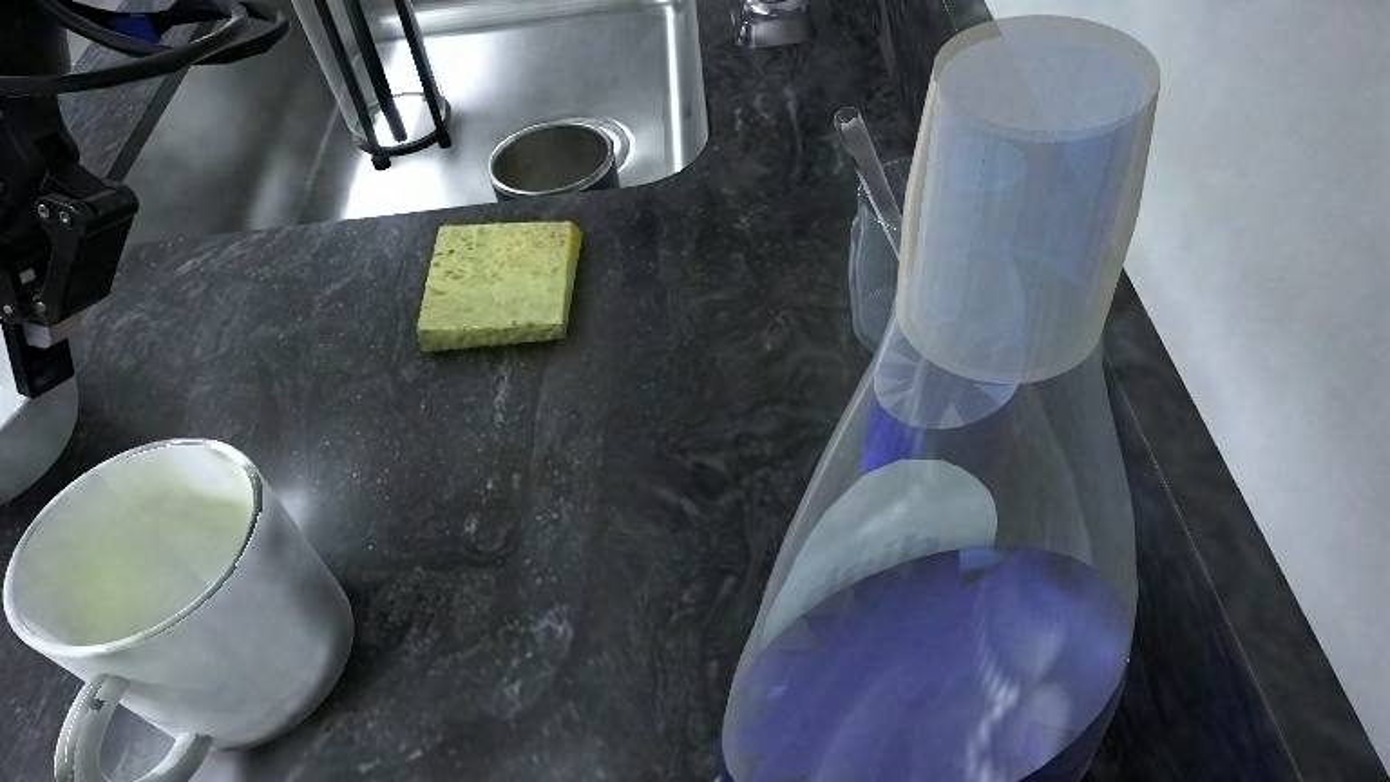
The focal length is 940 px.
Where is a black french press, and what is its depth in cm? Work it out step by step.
Pixel: (362, 80)
Opposite edges: (331, 88), (428, 52)
Size in the image = √((428 - 331)² + (88 - 52)²) = 103 px
Actual size ≈ 8.9 cm
Depth = focal length × actual size / size in the image = 940 × 8.9 / 103 = 81.2 cm
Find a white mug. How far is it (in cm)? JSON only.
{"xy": [234, 591], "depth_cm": 29.1}
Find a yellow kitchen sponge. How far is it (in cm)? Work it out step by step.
Pixel: (464, 281)
Opposite edges: (425, 290), (573, 280)
Size in the image = √((573 - 425)² + (290 - 280)²) = 148 px
Actual size ≈ 7.6 cm
Depth = focal length × actual size / size in the image = 940 × 7.6 / 148 = 48.3 cm
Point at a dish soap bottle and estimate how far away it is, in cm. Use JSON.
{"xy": [904, 619], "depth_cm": 15.3}
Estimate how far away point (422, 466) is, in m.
0.423
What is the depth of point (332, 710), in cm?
35.1
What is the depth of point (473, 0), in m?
0.991
